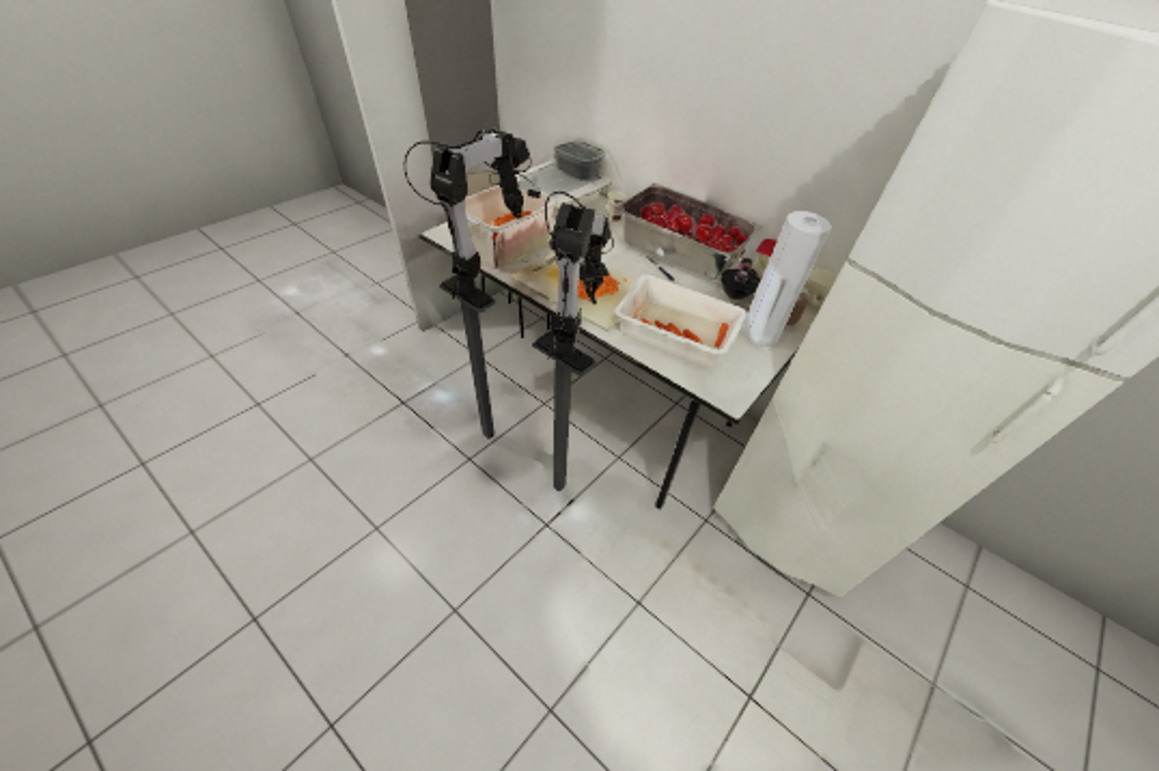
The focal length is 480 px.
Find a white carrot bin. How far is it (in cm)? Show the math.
Pixel: (662, 293)
Edge pixels: (622, 300), (734, 340)
Apparent size = sqrt((734 - 622)^2 + (340 - 300)^2) = 119 px
Physical size ≈ 40.0 cm
Distance = focal length * physical size / apparent size = 480 * 40.0 / 119 = 161.3 cm
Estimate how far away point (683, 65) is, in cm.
178.3
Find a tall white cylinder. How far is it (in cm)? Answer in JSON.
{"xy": [761, 315], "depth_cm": 159.8}
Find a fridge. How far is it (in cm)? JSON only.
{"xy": [873, 390], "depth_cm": 125.8}
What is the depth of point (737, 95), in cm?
172.9
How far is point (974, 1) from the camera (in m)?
1.254
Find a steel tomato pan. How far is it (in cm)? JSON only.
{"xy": [647, 237], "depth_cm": 193.6}
